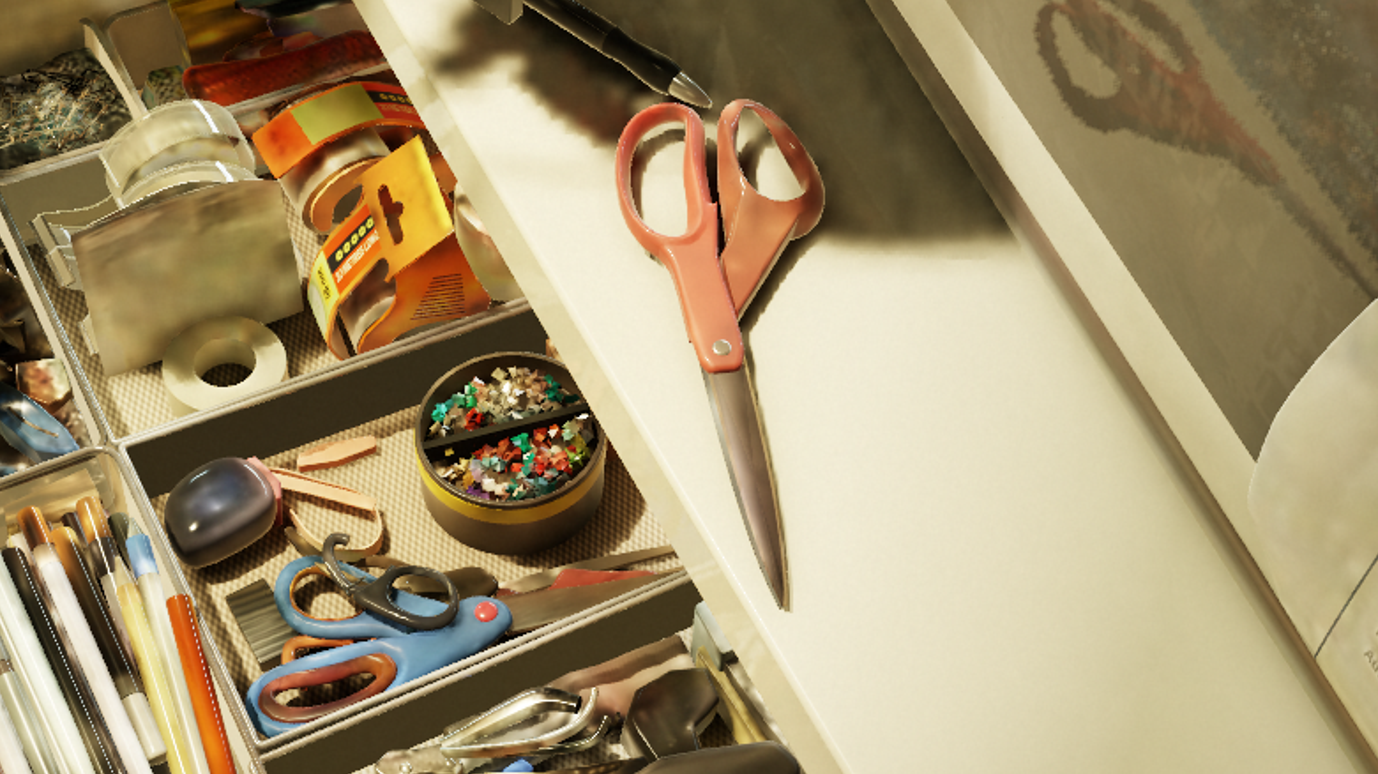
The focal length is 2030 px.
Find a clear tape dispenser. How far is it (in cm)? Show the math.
Pixel: (221, 260)
Opposite edges: (86, 305), (291, 235)
Size in the image = sqrt((291 - 86)**2 + (305 - 235)**2) = 217 px
Physical size ~ 9.1 cm
Depth = focal length * physical size / size in the image = 2030 * 9.1 / 217 = 85.1 cm
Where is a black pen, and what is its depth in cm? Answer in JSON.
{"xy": [668, 78], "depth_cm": 76.4}
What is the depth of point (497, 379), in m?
0.891
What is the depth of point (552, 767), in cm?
84.2
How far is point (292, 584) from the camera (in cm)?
84.8
